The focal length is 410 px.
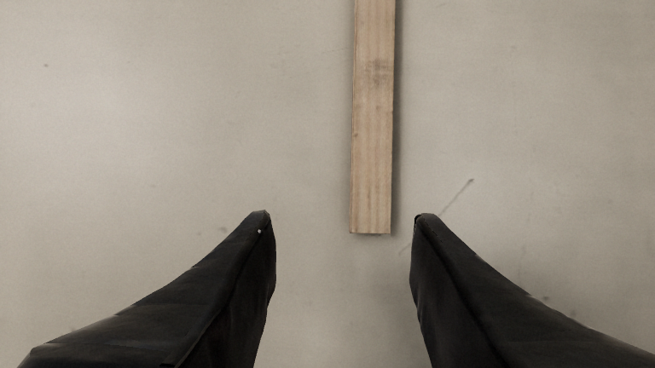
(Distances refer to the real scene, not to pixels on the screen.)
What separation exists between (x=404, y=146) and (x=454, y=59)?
46 millimetres

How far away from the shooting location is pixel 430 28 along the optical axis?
0.185m

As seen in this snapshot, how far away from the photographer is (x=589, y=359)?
0.057 meters

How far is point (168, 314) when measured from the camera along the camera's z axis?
6.7 cm

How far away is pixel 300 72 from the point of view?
0.185 m

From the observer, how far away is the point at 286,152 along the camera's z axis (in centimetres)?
18.3

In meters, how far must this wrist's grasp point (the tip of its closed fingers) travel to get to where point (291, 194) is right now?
0.065

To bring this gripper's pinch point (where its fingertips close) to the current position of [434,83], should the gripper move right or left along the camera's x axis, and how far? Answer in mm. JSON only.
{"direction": "right", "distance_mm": 43}

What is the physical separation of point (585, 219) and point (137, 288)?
0.200 metres

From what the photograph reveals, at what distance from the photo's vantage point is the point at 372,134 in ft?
0.576

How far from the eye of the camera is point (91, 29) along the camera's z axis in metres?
0.187

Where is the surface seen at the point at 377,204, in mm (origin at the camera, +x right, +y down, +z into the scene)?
(21, 9, 174)

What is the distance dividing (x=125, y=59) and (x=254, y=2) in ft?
0.210

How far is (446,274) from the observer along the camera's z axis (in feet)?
0.290

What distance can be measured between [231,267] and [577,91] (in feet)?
0.574

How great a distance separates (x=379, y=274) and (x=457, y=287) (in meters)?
0.101

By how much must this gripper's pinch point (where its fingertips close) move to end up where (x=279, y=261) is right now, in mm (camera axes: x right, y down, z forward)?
(-26, 19, 59)

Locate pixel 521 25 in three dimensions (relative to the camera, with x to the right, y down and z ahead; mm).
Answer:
(88, -72, 185)

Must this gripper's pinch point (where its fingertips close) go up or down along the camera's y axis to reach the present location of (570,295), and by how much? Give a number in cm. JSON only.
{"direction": "down", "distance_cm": 3.3}

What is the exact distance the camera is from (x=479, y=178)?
0.595 ft

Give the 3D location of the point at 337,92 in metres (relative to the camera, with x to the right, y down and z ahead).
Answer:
(0.004, -0.041, 0.184)

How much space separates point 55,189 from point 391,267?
15.4 cm
